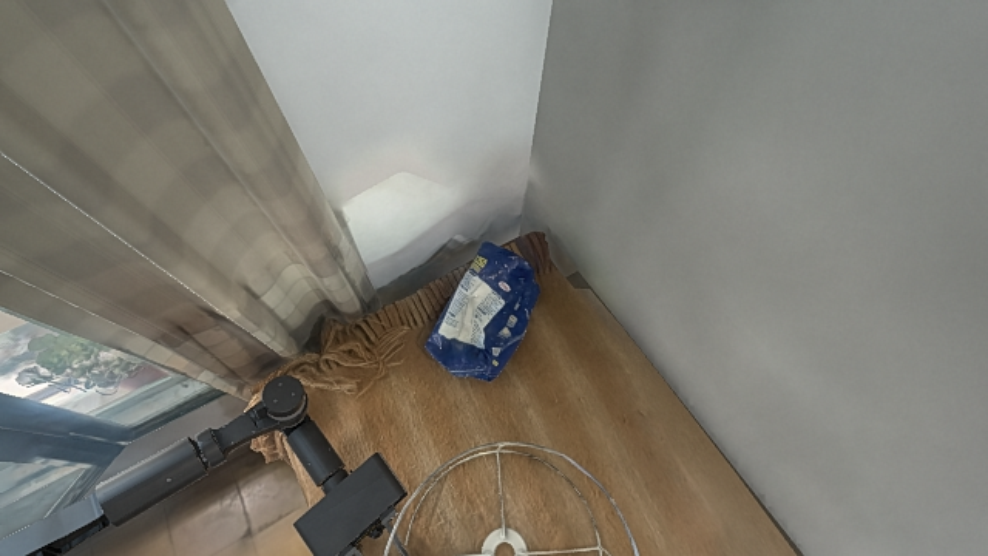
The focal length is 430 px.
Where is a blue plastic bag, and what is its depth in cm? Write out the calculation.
Pixel: (482, 300)
Edge pixels: (453, 375), (521, 257)
Size in the image = sqrt((521 - 453)^2 + (375 - 257)^2) = 136 px
Actual size ≈ 27.4 cm
Distance = focal length * actual size / size in the image = 430 * 27.4 / 136 = 86.6 cm
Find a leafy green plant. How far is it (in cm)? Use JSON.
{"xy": [62, 359], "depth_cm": 85.3}
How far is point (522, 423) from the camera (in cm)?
79.9
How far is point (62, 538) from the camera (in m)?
0.503
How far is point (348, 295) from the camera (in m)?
0.823
